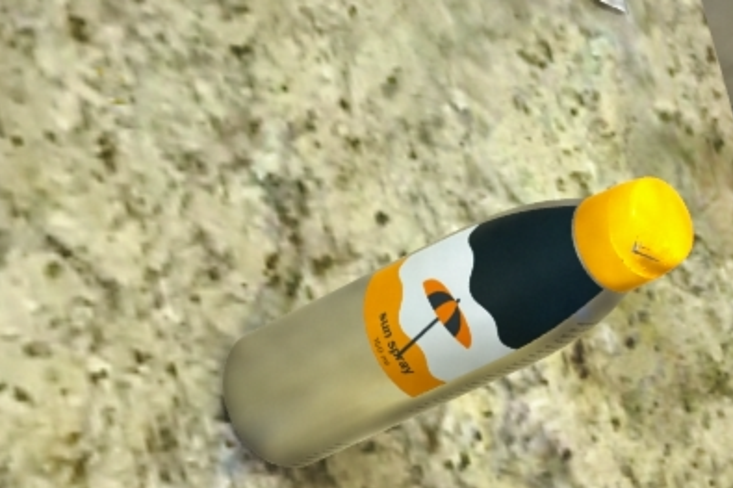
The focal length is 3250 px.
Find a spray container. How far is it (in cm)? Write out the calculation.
Location: (524, 292)
Endpoints: (386, 265), (451, 400)
Apparent size = √((451 - 386)² + (400 - 265)²) = 150 px
Physical size ≈ 5.2 cm
Depth = focal length · physical size / apparent size = 3250 · 5.2 / 150 = 112.7 cm
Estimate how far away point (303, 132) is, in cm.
123.9
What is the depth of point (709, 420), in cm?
137.7
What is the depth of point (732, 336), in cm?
140.7
